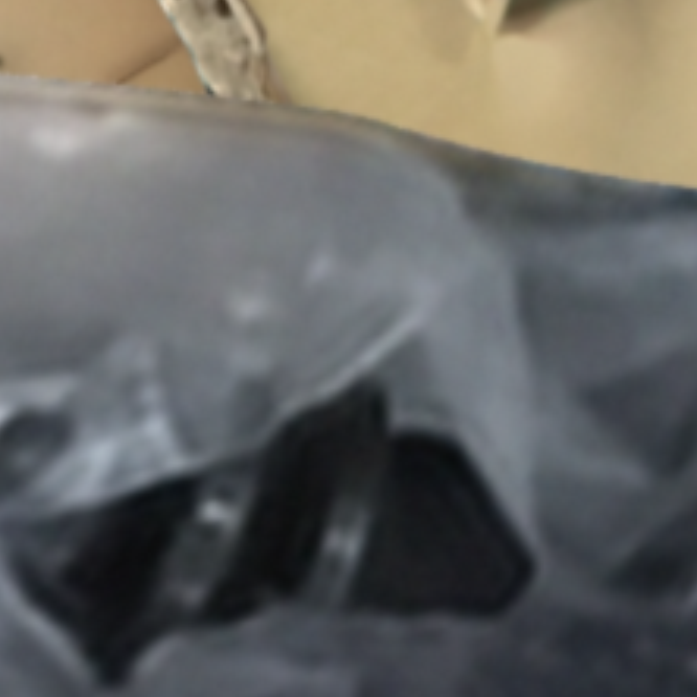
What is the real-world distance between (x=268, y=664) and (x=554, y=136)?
302mm

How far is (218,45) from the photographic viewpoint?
18.5cm

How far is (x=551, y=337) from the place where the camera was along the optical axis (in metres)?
0.09

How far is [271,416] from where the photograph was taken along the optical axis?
8.4 cm

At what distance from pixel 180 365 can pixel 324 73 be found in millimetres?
282

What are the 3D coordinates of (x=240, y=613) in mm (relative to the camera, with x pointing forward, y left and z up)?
(76, 5, -13)

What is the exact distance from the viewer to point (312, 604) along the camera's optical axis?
0.254ft

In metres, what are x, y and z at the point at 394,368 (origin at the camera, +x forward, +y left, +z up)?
(0.088, -0.003, -0.001)

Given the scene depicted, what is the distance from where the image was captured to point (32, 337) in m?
0.09

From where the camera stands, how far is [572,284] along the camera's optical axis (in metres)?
0.09

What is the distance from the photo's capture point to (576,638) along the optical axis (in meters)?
0.08

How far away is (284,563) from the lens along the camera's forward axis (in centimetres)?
7.8

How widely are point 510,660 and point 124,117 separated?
0.04 m

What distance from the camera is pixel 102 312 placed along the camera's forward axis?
0.09 meters

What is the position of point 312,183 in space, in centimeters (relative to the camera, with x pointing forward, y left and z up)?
(9.6, 0.2, 1.0)
